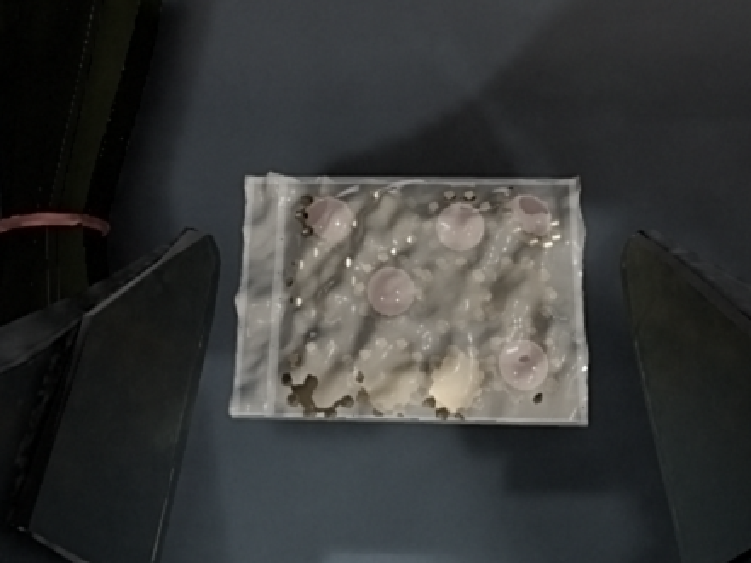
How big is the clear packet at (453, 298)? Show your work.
Real size ≈ 8.1 cm
Edge pixels: (237, 295), (582, 301)
Size in the image = √((582 - 237)² + (301 - 295)²) = 345 px
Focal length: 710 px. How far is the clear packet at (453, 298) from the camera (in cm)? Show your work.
Depth = focal length × real size / size in the image = 710 × 8.1 / 345 = 16.7 cm
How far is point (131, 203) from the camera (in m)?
0.18
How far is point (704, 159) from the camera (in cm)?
17.8
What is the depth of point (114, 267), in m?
0.18
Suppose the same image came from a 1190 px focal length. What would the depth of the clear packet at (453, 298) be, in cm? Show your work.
Depth = focal length × real size / size in the image = 1190 × 8.1 / 345 = 27.9 cm
